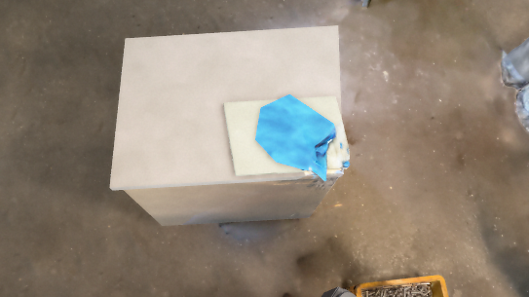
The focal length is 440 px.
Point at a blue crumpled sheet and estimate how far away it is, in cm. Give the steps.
Location: (291, 130)
Opposite edges: (258, 118), (328, 145)
Apparent size = √((328 - 258)² + (145 - 118)²) = 75 px
Physical size ≈ 19.5 cm
Depth = focal length · physical size / apparent size = 440 · 19.5 / 75 = 114.4 cm
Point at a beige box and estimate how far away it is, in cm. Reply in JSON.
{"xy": [156, 149], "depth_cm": 116.6}
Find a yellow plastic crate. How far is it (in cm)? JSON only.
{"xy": [440, 296], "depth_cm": 151.1}
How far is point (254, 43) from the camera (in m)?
1.242
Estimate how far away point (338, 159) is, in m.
1.139
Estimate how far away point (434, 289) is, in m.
1.555
